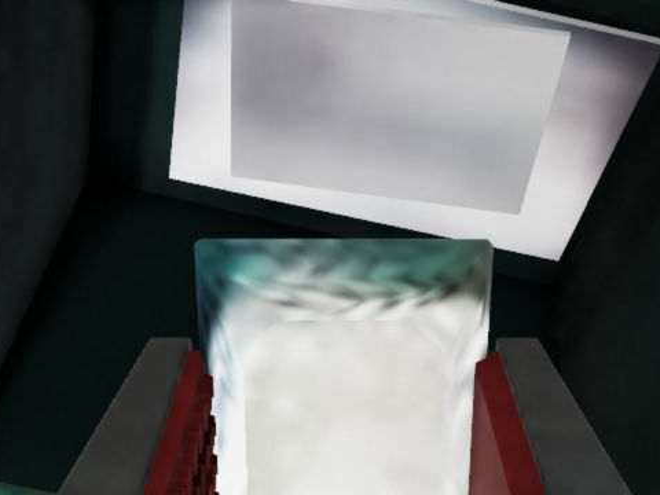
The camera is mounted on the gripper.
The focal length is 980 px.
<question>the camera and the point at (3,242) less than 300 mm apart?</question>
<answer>yep</answer>
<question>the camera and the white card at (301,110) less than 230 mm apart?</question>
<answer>yep</answer>
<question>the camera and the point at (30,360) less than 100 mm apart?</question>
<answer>nope</answer>
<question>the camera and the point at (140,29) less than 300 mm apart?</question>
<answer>yep</answer>
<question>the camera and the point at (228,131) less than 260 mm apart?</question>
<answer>yep</answer>
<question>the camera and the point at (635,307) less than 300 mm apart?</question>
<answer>yep</answer>
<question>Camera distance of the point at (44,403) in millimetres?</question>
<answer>~164 mm</answer>
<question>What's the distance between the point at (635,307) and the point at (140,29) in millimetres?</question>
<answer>~100 mm</answer>
